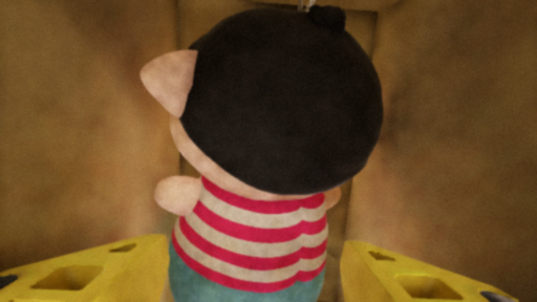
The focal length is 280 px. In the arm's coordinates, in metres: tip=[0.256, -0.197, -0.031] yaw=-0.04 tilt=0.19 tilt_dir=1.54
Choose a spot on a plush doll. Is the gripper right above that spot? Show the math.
Plush doll: pixel (264, 219)
Going straight down, the gripper lands at: (260, 199)
Offset right in the image ≈ 0.002 m
Offset up in the image ≈ -0.009 m
Image right, in the arm's axes = (cos(yaw), sin(yaw)) = (cos(-0.04), sin(-0.04)) = (0.999, -0.040)
Image up, in the arm's axes = (-sin(yaw), cos(yaw)) = (0.040, 0.999)
Move = offset right * image right + offset up * image up = 0.002 * (0.999, -0.040) + (-0.009) * (0.040, 0.999) = (0.002, -0.009) m
Target = tip + move = (0.256, -0.197) + (0.002, -0.009) = (0.258, -0.206) m
Distance to move = sqrt(0.002^2 + (-0.009)^2) = 0.009 m
Lined up (within 0.02 m)? 0.009 < 0.02, so yes
